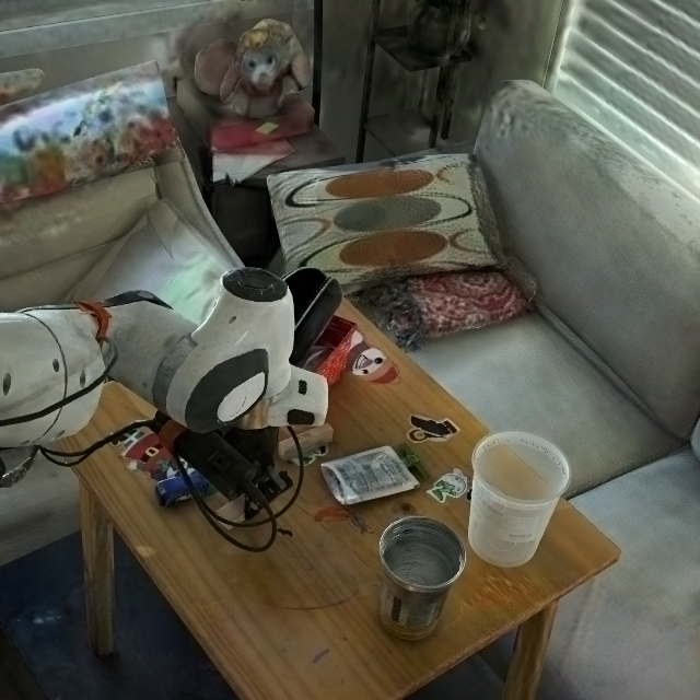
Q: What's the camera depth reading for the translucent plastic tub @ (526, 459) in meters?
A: I'd say 1.40 m.
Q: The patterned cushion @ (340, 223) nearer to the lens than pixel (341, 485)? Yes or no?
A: No.
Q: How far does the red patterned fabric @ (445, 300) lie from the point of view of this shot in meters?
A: Roughly 2.56 m from the viewpoint.
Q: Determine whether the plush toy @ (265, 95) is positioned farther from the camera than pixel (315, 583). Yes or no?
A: Yes.
